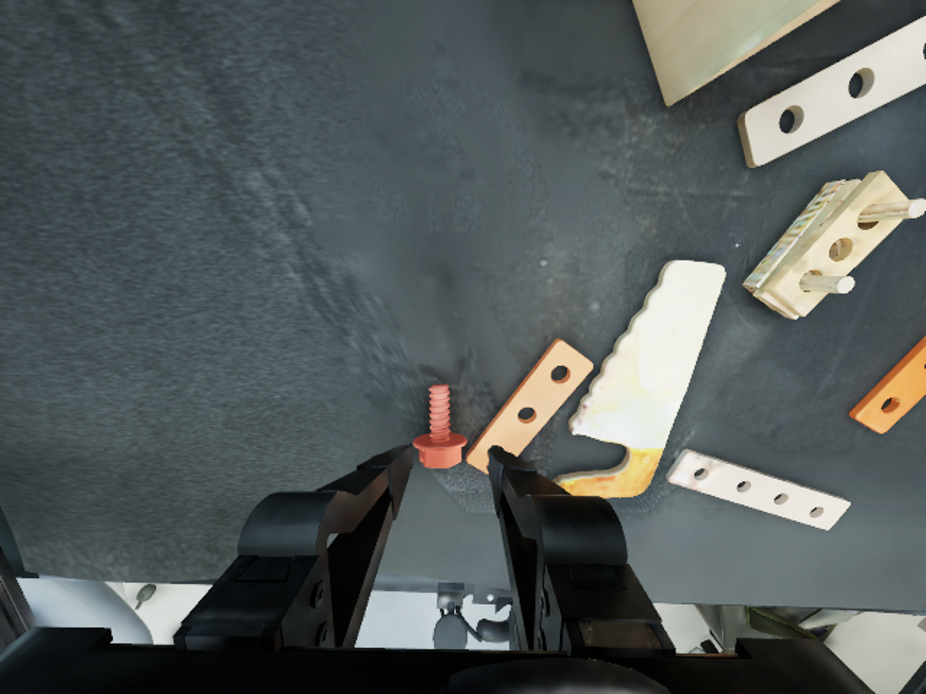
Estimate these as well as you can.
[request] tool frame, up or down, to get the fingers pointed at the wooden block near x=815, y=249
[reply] up
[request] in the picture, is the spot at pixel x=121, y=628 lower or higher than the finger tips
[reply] lower
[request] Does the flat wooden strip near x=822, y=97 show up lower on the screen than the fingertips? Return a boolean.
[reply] false
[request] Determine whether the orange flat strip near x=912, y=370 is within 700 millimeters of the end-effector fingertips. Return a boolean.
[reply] true
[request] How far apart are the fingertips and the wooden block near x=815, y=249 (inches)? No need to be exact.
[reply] about 9 inches
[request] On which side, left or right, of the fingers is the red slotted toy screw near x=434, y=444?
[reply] left
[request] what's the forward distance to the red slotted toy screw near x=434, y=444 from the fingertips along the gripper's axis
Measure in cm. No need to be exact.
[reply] about 4 centimeters
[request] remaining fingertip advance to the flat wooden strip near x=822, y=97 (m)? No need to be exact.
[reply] about 0.03 meters
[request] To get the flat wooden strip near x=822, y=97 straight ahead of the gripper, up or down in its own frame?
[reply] up
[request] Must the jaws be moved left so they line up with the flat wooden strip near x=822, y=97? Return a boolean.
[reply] false
